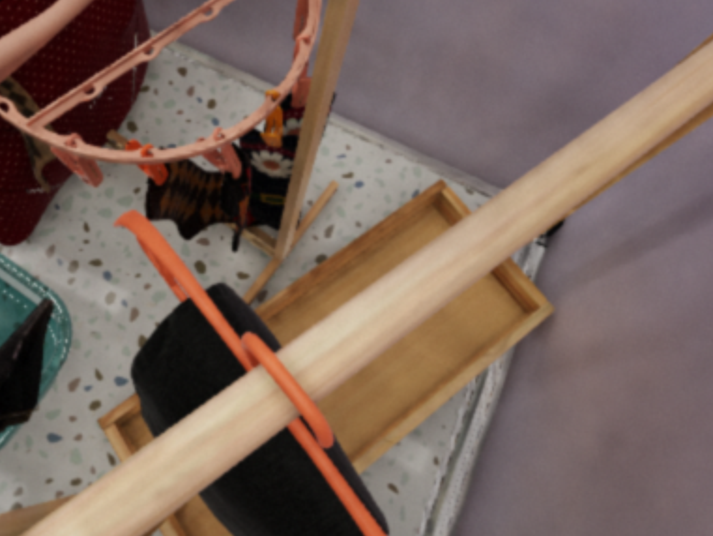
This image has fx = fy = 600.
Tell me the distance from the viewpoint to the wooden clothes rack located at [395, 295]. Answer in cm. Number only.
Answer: 27.6
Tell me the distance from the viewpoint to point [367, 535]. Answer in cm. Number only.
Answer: 33.2
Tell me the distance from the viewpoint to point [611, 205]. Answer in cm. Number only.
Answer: 81.6
